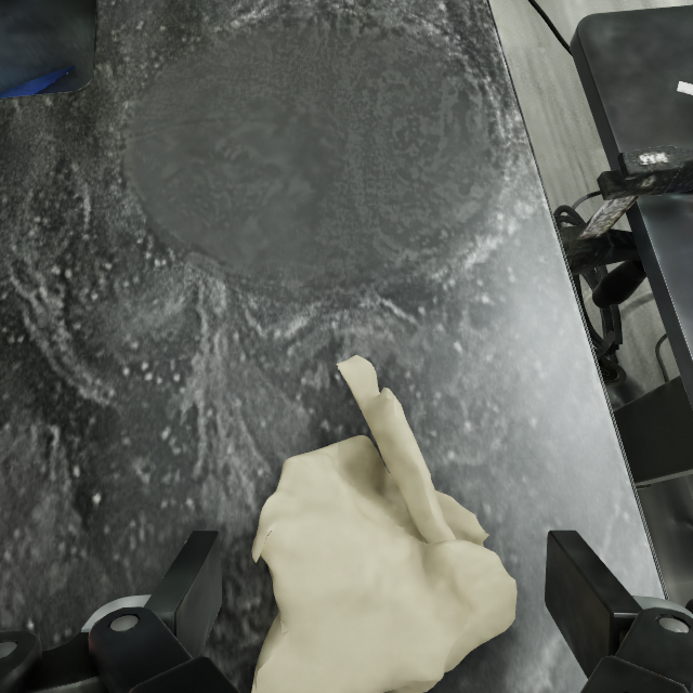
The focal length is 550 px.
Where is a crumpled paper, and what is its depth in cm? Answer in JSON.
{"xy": [341, 623], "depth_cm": 12.9}
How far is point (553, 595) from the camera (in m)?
0.139
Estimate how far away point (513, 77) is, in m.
1.368
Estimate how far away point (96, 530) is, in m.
0.172
